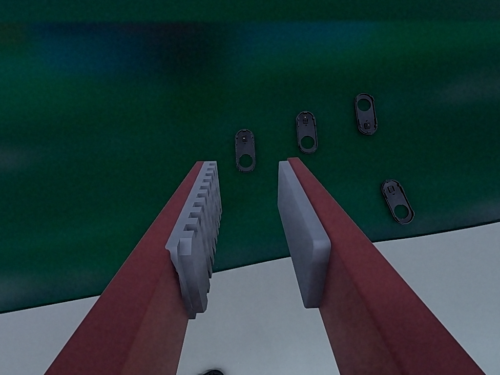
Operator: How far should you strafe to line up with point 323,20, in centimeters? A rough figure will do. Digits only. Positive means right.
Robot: +6
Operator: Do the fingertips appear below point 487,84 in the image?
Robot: yes
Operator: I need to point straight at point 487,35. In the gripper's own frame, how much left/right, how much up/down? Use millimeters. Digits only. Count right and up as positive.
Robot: [+191, +63]
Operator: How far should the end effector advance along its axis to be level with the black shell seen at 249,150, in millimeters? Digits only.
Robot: 82
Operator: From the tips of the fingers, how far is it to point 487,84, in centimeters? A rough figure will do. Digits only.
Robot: 22
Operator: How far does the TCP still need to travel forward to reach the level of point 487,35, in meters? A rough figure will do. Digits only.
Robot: 0.13
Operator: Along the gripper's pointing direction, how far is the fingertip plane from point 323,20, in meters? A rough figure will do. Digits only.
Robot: 0.14
